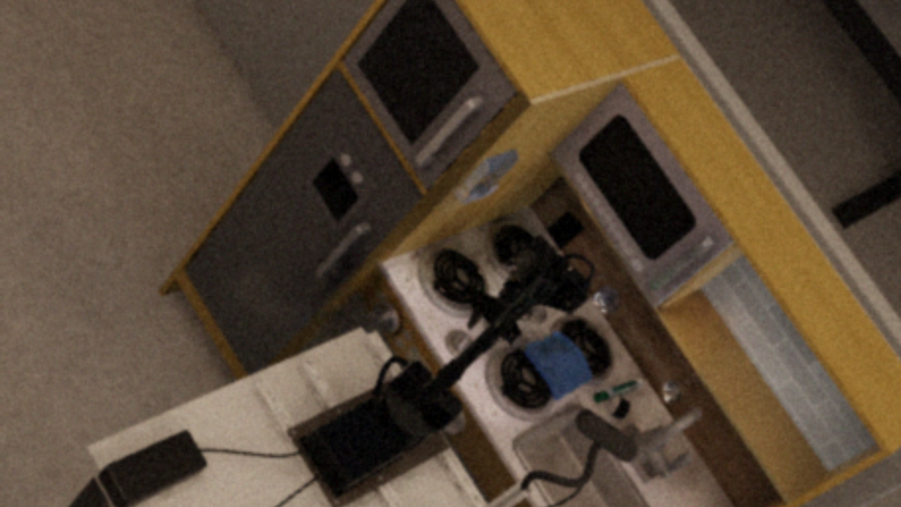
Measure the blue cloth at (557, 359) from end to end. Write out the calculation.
Actual size ≈ 10.2 cm
Opposite edges: (544, 337), (576, 388)
Size in pixels = √((576 - 544)² + (388 - 337)²) = 60 px
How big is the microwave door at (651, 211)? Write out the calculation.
Actual size ≈ 30.2 cm
Opposite edges: (585, 118), (695, 273)
Size in pixels = √((695 - 585)² + (273 - 118)²) = 190 px
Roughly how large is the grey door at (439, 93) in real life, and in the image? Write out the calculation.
Actual size ≈ 25.2 cm
Opposite edges: (382, 9), (472, 141)
Size in pixels = √((472 - 382)² + (141 - 9)²) = 160 px
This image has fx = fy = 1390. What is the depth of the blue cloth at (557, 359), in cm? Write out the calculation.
Depth = focal length · actual size / size in pixels = 1390 · 10.2 / 60 = 236.3 cm
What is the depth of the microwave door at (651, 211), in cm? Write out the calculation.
Depth = focal length · actual size / size in pixels = 1390 · 30.2 / 190 = 220.9 cm
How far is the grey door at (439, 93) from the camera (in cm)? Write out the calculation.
Depth = focal length · actual size / size in pixels = 1390 · 25.2 / 160 = 218.9 cm
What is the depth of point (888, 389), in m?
2.072
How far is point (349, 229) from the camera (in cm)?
230.3
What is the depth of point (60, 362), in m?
2.542
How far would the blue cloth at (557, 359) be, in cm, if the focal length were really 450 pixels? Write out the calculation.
Depth = focal length · actual size / size in pixels = 450 · 10.2 / 60 = 76.5 cm
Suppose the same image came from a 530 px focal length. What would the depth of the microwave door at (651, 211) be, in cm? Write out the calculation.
Depth = focal length · actual size / size in pixels = 530 · 30.2 / 190 = 84.2 cm
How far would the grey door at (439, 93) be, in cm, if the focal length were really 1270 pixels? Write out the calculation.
Depth = focal length · actual size / size in pixels = 1270 · 25.2 / 160 = 200.0 cm
